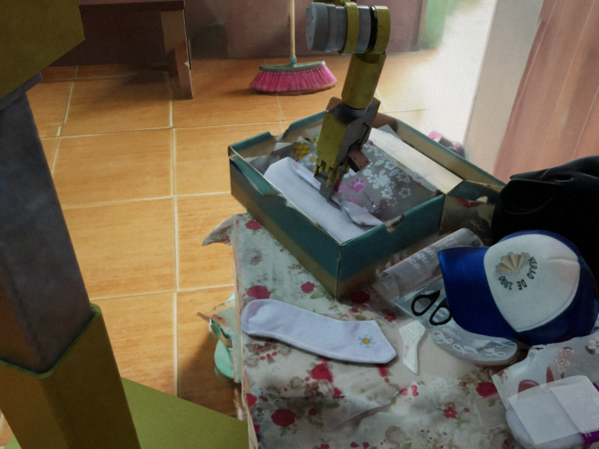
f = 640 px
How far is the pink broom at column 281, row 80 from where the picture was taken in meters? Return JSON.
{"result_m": 2.977}
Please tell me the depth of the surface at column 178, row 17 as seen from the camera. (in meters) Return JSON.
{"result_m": 2.693}
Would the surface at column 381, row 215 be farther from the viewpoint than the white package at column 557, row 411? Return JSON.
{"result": true}
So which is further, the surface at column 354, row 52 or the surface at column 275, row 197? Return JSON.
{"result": "surface at column 275, row 197"}
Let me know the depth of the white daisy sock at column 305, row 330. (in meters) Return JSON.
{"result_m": 1.032}
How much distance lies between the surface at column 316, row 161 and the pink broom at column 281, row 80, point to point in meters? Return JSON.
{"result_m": 2.004}
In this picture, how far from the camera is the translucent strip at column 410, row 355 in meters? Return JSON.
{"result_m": 1.006}
